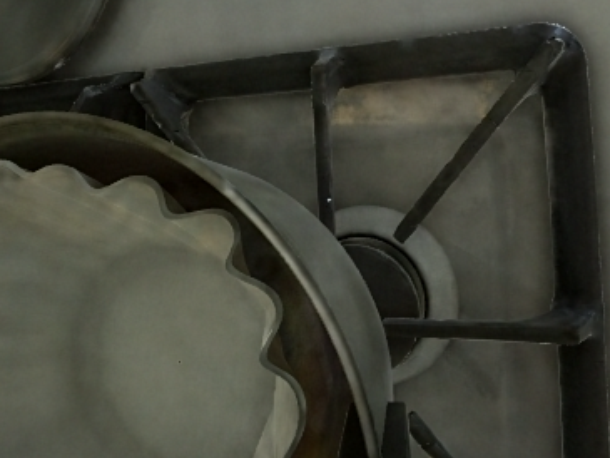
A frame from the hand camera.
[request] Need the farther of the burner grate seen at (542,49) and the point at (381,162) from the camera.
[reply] The point at (381,162)
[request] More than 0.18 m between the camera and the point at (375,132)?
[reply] Yes
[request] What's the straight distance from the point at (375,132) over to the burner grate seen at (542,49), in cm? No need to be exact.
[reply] 10 cm
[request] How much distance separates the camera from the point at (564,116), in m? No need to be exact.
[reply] 0.16 m
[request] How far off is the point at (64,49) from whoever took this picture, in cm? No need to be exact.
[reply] 25 cm
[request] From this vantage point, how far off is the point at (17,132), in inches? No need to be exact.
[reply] 5 in
